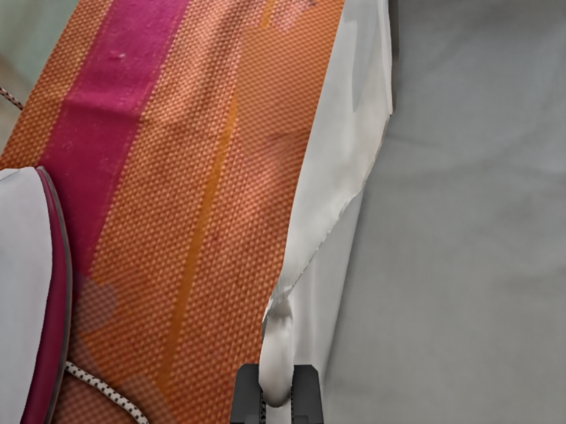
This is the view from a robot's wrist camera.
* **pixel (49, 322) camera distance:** 26.0 cm
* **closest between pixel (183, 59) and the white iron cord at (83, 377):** the white iron cord at (83, 377)
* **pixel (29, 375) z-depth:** 24.4 cm
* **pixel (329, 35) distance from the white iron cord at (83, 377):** 38.9 cm
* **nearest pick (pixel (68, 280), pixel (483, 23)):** pixel (68, 280)
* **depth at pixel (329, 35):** 36.0 cm
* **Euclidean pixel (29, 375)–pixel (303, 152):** 27.9 cm
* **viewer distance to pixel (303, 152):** 32.6 cm
